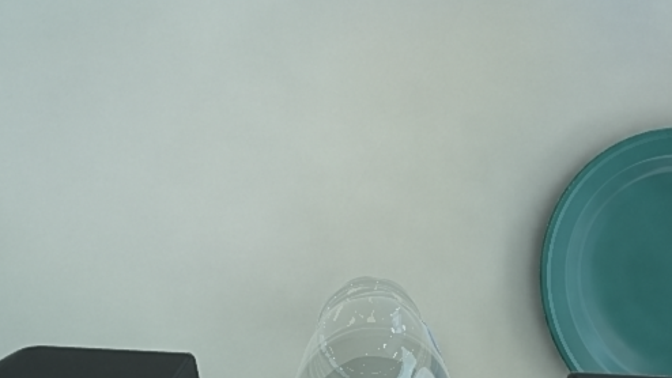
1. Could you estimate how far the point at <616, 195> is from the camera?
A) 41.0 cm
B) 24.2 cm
B
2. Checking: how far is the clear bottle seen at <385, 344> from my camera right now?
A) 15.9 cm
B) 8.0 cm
A
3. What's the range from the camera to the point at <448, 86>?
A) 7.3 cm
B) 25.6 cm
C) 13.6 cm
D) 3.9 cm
B
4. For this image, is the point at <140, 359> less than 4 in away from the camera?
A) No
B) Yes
B
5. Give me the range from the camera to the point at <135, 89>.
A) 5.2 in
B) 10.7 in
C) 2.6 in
B
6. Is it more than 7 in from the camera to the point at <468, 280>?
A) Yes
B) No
A
